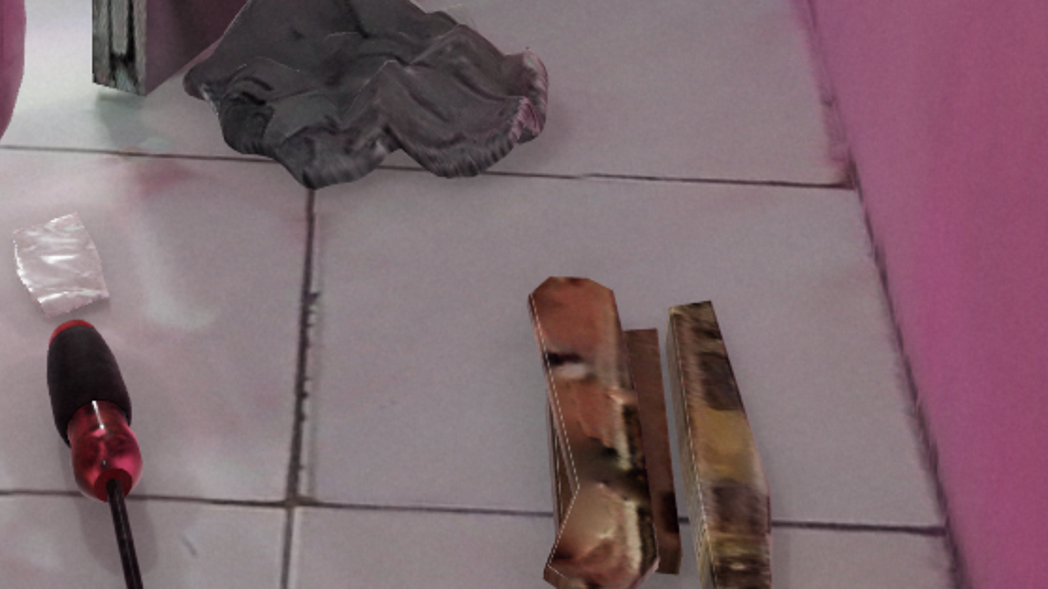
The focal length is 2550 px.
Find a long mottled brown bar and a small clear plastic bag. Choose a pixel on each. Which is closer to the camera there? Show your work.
Long mottled brown bar: pixel (730, 524), depth ≈ 103.6 cm
Small clear plastic bag: pixel (63, 251), depth ≈ 121.8 cm
Comparison: 103.6 < 121.8
Closer to the camera: long mottled brown bar
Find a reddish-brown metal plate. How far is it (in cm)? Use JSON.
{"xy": [614, 503], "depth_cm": 103.9}
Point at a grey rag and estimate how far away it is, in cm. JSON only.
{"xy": [396, 87], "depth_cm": 129.8}
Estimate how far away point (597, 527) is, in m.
1.02
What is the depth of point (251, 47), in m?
1.35
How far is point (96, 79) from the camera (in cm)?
135.7
